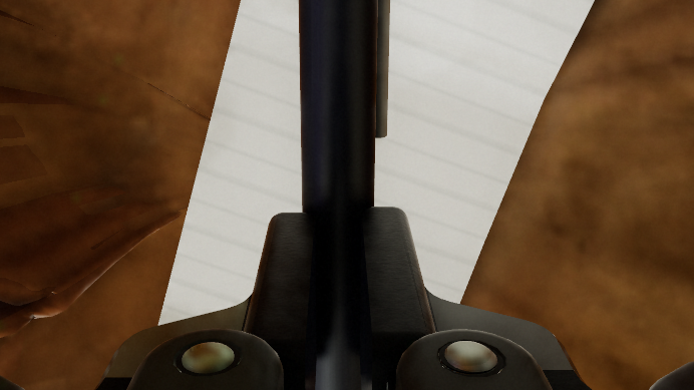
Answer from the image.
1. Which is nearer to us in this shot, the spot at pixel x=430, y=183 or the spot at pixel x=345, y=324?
the spot at pixel x=345, y=324
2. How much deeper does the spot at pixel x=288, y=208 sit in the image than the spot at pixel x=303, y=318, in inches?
approximately 4.6in
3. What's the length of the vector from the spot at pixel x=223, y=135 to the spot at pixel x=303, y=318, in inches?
approximately 4.6in
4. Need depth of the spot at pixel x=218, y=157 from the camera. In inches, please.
approximately 7.2in
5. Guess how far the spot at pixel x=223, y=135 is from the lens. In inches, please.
approximately 7.2in
